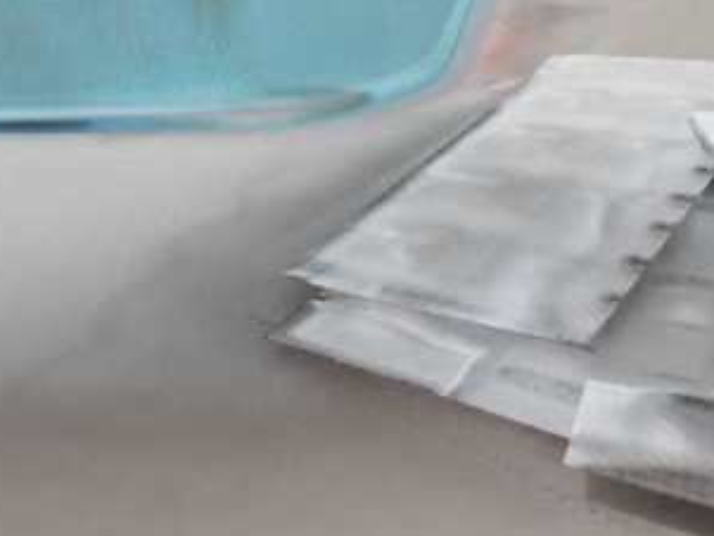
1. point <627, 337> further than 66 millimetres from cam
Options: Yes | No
Yes
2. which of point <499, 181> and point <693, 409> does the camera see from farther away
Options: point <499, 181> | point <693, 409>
point <499, 181>
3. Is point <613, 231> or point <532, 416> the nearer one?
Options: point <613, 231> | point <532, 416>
point <532, 416>
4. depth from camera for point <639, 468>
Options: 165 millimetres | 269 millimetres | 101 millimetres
101 millimetres
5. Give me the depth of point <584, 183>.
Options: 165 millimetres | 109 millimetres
165 millimetres
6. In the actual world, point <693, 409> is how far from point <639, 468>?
11 millimetres
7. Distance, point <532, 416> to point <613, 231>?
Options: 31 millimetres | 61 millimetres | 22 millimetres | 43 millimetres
43 millimetres
